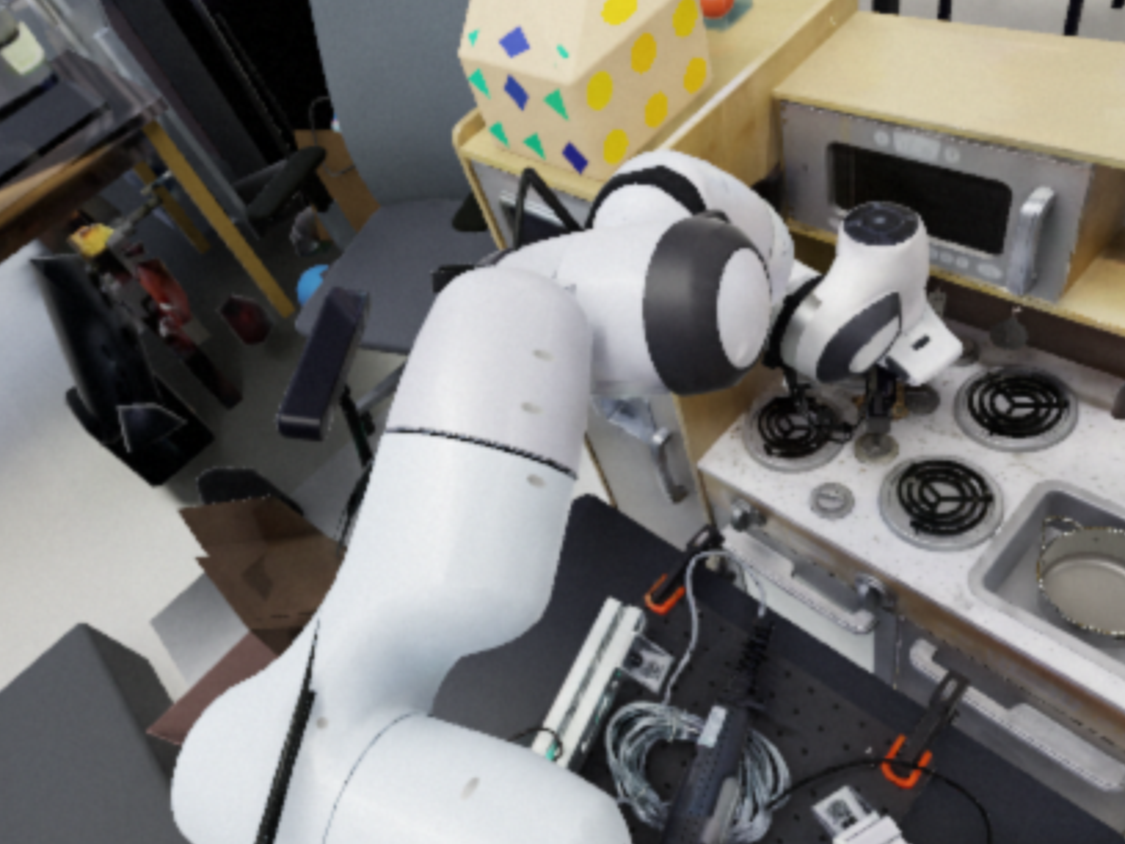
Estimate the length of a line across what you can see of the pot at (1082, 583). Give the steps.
Real size ~ 13.5 cm
Edge pixels: (1107, 647), (1116, 529)
Size in pixels = sqrt((1116 - 1107)**2 + (647 - 529)**2) = 118 px
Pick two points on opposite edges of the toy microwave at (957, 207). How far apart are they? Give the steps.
Real size ~ 30.3 cm
Edge pixels: (786, 171), (1078, 233)
Size in pixels = sqrt((1078 - 786)**2 + (233 - 171)**2) = 299 px
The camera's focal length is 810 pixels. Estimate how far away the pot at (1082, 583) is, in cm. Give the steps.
Distance = focal length * real size / size in pixels = 810 * 13.5 / 118 = 92.7 cm
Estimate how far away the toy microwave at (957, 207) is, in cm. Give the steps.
Distance = focal length * real size / size in pixels = 810 * 30.3 / 299 = 82.1 cm
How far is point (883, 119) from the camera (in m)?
0.788
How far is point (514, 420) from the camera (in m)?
0.402
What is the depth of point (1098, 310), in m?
0.782
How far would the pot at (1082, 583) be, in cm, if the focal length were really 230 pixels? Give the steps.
Distance = focal length * real size / size in pixels = 230 * 13.5 / 118 = 26.3 cm
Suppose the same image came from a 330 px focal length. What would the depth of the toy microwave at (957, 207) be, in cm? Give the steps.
Distance = focal length * real size / size in pixels = 330 * 30.3 / 299 = 33.4 cm
